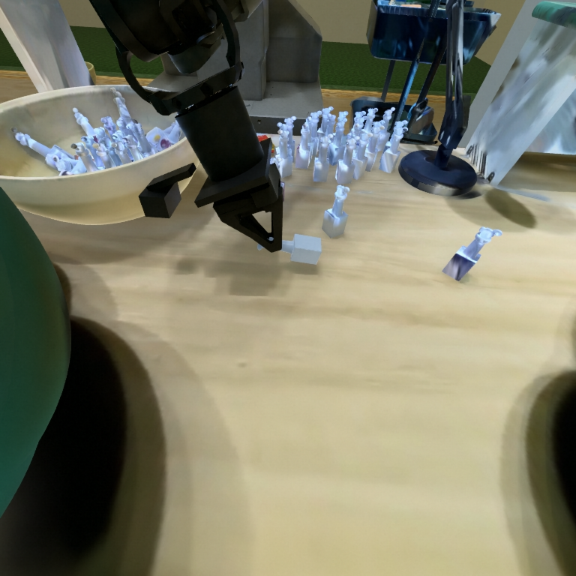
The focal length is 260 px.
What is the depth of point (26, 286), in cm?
12.1
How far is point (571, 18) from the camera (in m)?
0.328
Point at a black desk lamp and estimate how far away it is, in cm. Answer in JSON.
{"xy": [427, 177], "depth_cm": 44.7}
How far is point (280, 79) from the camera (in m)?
0.786
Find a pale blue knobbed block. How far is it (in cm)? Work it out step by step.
Pixel: (460, 258)
Edge pixels: (449, 275), (491, 229)
Size in the image = √((491 - 449)² + (275 - 229)²) = 62 px
True size ≈ 7.1 cm
Distance from the camera = focal length · true size / size in the image = 260 · 7.1 / 62 = 29.8 cm
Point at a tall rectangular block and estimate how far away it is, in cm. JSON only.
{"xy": [548, 55], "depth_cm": 37.9}
